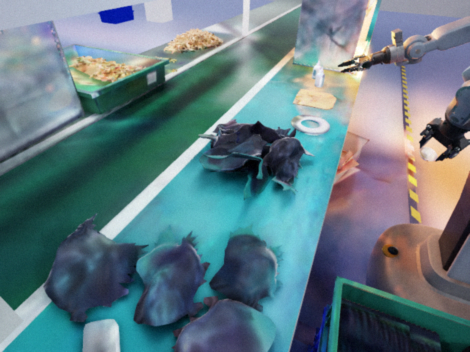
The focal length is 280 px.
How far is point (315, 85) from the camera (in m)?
1.290
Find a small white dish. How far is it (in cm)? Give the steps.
Pixel: (427, 153)
Endpoints: (421, 148), (434, 161)
Apparent span = √((434 − 421)² + (161 − 148)²) = 18 px
Actual span ≈ 4.7 cm
Distance from the camera = focal length × actual span ÷ apparent span = 280 × 4.7 ÷ 18 = 73.1 cm
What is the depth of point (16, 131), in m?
0.808
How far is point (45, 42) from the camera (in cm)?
81.3
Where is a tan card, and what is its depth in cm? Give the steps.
Pixel: (320, 99)
Endpoints: (296, 95), (334, 103)
Apparent span = √((334 − 296)² + (103 − 95)²) = 39 px
Actual span ≈ 16.2 cm
Distance from the camera = focal length × actual span ÷ apparent span = 280 × 16.2 ÷ 39 = 116.3 cm
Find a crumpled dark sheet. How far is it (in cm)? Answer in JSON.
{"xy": [289, 187], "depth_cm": 68.8}
